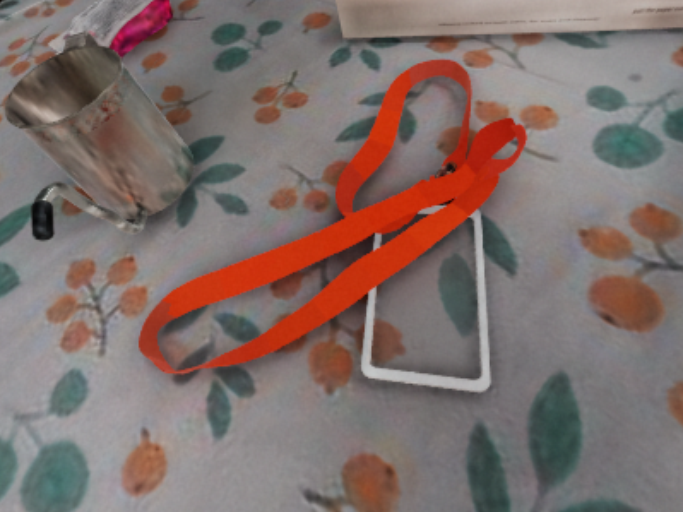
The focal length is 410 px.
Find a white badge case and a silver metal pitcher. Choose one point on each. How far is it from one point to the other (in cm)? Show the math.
White badge case: pixel (433, 333), depth ≈ 19.5 cm
Silver metal pitcher: pixel (95, 119), depth ≈ 21.1 cm
Difference in the image plane ≈ 20.0 cm
Depth difference = 21.1 − 19.5 = 1.6 cm
Total distance = √(difference in the image plane² + depth difference²) = √(20.0² + 1.6²) = 20.1 cm
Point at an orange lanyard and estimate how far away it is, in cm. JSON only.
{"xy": [468, 199], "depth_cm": 22.3}
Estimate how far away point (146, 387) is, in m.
0.210
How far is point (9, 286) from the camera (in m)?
0.262
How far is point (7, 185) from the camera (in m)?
0.316
